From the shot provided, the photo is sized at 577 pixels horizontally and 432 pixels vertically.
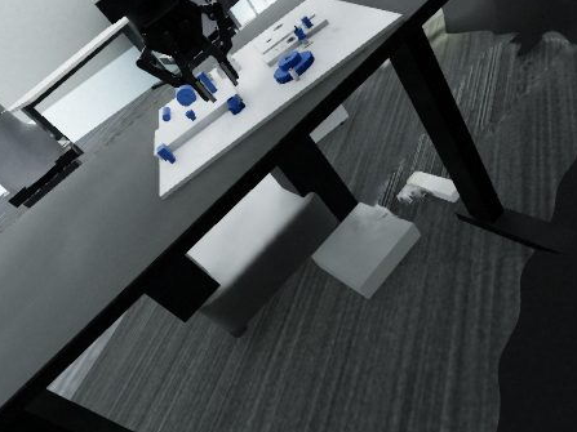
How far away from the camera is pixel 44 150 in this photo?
1.049 m

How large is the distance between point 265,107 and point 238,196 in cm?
14.4

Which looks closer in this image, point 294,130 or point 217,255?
point 294,130

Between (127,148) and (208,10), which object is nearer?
(208,10)

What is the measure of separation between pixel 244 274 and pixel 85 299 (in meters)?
0.835

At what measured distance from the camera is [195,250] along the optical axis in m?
1.563

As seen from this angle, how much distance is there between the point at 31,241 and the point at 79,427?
1.039 ft

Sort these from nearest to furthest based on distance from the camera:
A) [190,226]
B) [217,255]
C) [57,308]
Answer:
[190,226] → [57,308] → [217,255]

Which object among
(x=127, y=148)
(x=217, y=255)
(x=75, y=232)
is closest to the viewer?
(x=75, y=232)

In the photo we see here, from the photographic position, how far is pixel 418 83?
90.2 cm

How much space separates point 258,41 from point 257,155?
15.06 inches

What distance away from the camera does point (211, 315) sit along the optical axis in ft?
4.455

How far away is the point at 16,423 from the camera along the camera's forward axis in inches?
28.48

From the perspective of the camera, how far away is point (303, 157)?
1350 mm

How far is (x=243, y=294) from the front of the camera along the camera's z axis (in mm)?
1364

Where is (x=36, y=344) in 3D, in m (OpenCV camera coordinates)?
(-0.262, 0.133, 0.512)

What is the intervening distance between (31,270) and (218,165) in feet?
1.120

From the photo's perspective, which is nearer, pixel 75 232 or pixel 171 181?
pixel 171 181

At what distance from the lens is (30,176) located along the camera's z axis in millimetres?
1033

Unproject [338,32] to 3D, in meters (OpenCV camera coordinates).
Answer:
(0.077, -0.271, 0.624)

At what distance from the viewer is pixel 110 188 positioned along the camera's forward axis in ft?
2.460

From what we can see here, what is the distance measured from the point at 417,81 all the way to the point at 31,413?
0.895m

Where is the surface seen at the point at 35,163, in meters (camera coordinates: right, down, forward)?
(-0.544, -0.125, 1.033)
